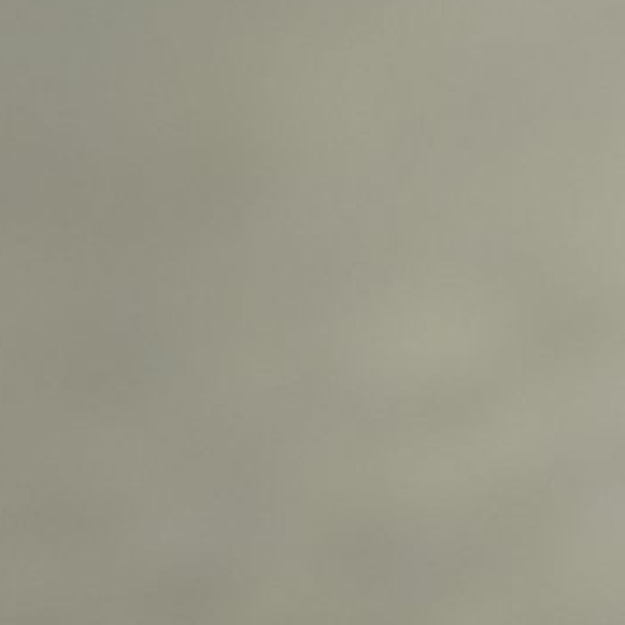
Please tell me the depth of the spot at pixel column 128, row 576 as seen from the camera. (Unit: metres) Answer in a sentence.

The spot at pixel column 128, row 576 lies at roughly 3.88 m from the camera.

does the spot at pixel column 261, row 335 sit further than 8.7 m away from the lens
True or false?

False

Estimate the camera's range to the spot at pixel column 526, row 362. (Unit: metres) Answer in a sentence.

The camera's distance to the spot at pixel column 526, row 362 comes out to 3.98 m.

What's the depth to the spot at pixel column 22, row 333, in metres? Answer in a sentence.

The distance between the lens and the spot at pixel column 22, row 333 is 3.71 m.

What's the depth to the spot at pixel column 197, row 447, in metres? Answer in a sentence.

In camera coordinates, the spot at pixel column 197, row 447 has a depth of 3.85 m.

